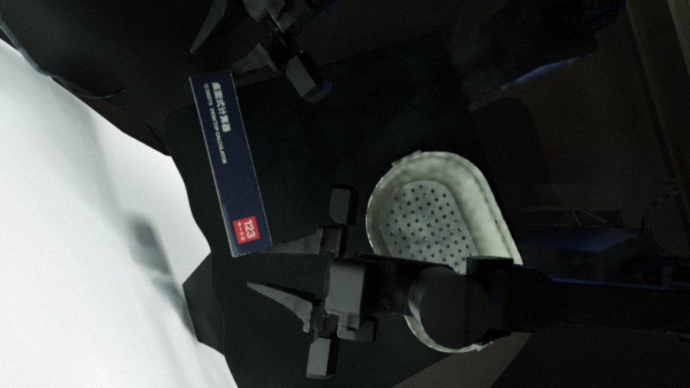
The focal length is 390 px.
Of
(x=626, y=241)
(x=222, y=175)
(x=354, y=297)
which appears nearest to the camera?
(x=354, y=297)

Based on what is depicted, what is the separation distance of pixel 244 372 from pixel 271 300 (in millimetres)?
106

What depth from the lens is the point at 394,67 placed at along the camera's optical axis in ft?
2.142

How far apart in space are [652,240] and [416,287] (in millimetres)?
689

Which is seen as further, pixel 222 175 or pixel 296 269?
pixel 296 269

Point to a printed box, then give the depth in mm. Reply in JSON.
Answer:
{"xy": [243, 221], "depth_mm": 378}

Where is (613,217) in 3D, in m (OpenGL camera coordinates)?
(0.763, -0.068, -1.123)

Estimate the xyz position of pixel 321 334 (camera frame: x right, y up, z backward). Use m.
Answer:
(-0.023, -0.141, -0.397)

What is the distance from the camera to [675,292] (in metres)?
0.372

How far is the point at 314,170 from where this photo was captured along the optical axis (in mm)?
610

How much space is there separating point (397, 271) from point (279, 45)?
251 millimetres

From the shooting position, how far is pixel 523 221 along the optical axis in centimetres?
135.3

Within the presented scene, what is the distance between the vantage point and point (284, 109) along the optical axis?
0.604m

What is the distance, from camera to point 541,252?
0.878 m

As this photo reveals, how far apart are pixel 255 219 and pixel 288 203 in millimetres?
217

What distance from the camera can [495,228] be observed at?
0.636 metres

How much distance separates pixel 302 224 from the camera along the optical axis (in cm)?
60.1

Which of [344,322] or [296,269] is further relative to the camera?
[296,269]
